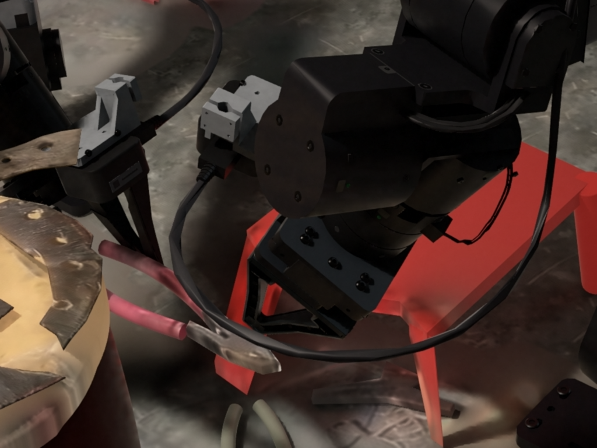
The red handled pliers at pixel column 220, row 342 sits 42.7in from the camera.
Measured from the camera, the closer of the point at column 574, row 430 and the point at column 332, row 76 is the point at column 332, row 76.
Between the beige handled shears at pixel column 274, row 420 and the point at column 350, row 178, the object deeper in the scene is the beige handled shears at pixel column 274, row 420.
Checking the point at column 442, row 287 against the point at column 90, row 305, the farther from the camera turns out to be the point at column 442, row 287.
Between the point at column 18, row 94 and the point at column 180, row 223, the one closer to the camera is the point at column 180, row 223.
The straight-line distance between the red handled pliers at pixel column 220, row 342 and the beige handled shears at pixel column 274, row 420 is 6.2in.
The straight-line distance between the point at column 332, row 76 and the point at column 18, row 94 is 13.6in.
